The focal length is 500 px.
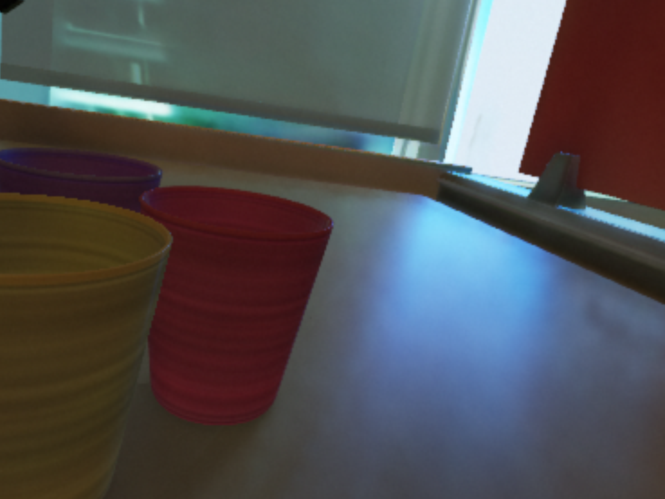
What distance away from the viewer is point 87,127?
80.7cm

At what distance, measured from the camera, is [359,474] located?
0.617 feet

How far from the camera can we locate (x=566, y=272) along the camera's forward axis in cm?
57.1

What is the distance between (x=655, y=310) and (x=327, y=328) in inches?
13.51

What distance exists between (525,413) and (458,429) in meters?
0.046

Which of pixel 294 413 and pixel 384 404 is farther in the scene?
pixel 384 404

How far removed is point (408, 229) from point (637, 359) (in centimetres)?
32.4

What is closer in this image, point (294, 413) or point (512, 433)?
point (294, 413)

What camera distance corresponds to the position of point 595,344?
1.214ft

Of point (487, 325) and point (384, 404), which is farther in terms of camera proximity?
point (487, 325)

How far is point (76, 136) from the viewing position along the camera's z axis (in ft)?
2.646

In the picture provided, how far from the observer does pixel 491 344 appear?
33.3 cm

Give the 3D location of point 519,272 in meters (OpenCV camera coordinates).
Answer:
(0.187, 0.023, 0.533)

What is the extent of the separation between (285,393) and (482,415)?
9.4cm

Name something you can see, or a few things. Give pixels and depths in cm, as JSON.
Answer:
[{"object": "pink plastic cup", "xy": [197, 341], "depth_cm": 17.8}, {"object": "yellow plastic cup", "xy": [18, 373], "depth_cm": 10.5}]

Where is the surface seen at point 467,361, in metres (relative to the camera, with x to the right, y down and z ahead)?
(0.076, 0.064, 0.302)

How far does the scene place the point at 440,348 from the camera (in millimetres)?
312

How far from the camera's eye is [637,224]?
665mm
